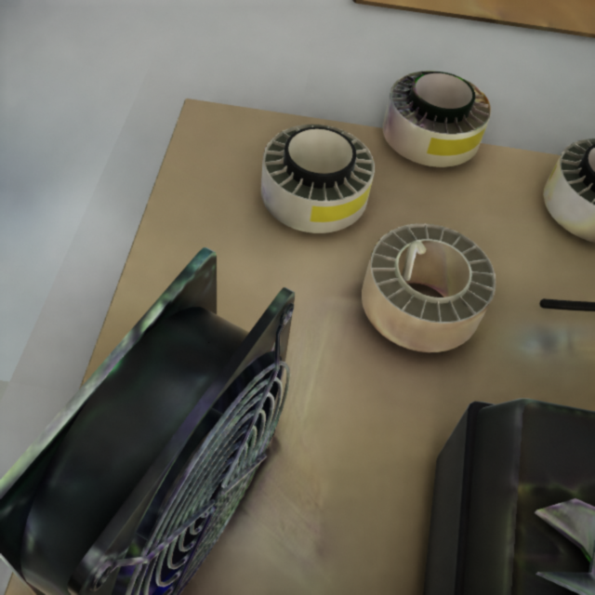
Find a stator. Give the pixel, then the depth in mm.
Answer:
[308,173], 404 mm

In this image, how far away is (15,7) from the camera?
1.774 ft

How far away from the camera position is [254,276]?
406 millimetres

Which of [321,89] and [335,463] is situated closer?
[335,463]

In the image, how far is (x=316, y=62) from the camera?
1.748ft

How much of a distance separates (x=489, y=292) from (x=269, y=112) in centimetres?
21.4

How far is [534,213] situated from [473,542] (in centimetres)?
25.7

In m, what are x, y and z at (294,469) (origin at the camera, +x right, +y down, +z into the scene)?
(-0.002, 0.083, 0.340)

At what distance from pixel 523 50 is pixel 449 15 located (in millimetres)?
68

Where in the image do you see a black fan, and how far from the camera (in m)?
(198, 431), 0.253 m

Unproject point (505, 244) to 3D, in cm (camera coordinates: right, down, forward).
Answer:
(12.9, -3.3, 43.7)

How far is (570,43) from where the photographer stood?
0.578m

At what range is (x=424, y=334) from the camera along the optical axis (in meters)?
0.361

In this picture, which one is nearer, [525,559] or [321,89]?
[525,559]

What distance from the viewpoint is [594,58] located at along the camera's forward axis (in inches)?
22.36

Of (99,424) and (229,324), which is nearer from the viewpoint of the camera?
(99,424)

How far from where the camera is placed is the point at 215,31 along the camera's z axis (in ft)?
1.789

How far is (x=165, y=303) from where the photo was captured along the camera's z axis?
243 millimetres

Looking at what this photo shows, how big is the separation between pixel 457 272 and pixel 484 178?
11.5 cm
